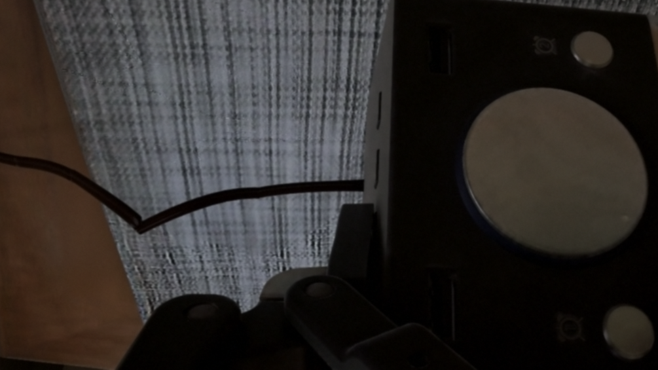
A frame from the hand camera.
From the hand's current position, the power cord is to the left.
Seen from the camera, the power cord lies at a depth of nine inches.
